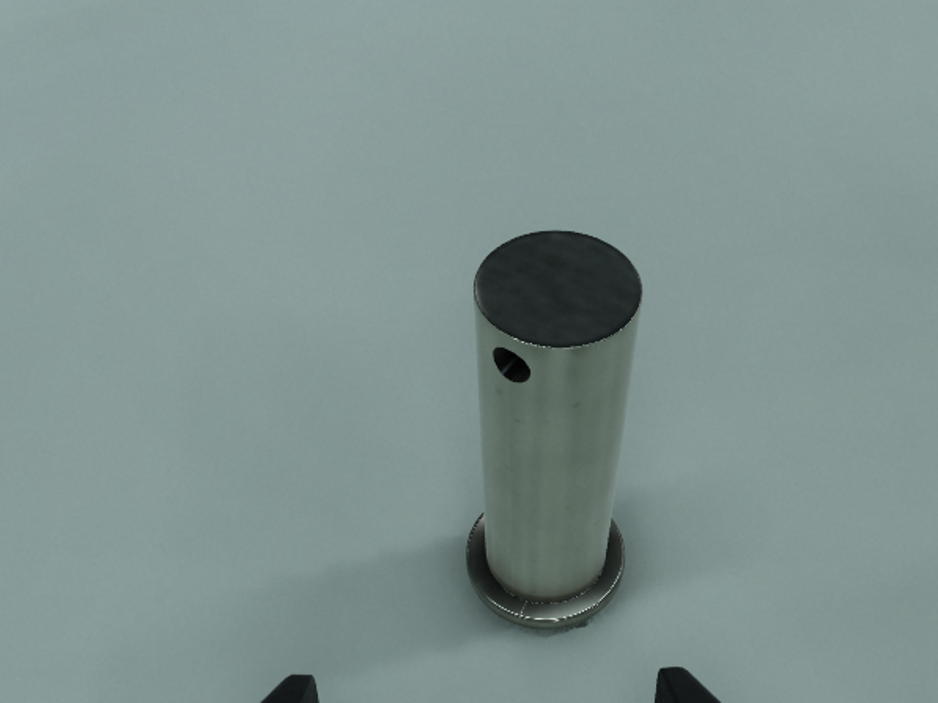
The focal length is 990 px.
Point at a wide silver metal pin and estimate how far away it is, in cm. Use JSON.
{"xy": [576, 307], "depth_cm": 11.1}
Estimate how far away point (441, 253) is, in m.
0.210
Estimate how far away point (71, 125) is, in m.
0.244
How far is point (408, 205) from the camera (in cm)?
22.0
